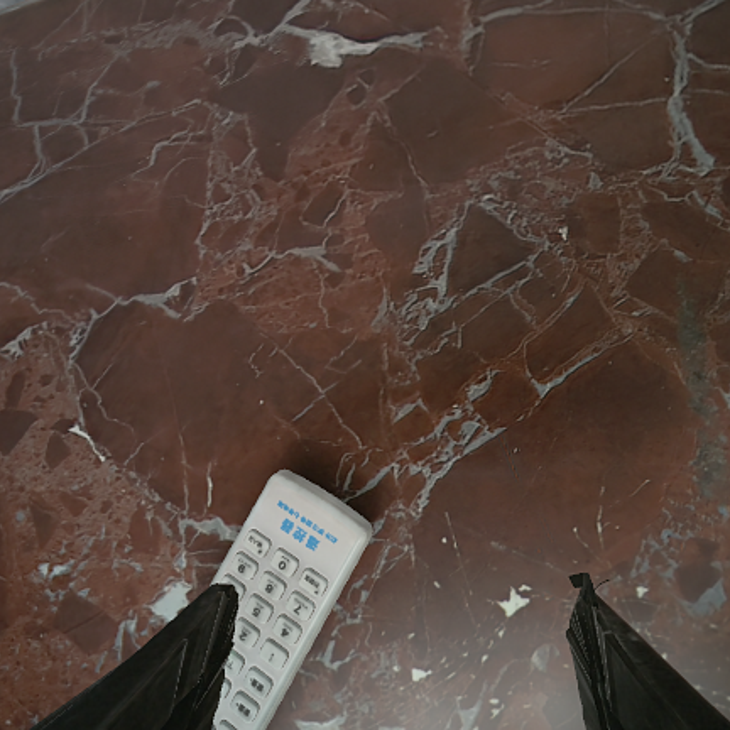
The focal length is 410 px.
Input: Operator question: is the point at (x=9, y=163) on the right of the gripper?
Output: no
Input: Would the point at (x=9, y=163) remain out ahead of the end effector after it moves 0.15 meters forward?
Output: yes
Input: In this wrist-cam shot, should you move up or down to point straight at the point at (x=9, y=163)?
Output: Head up to aim at the point at (x=9, y=163).
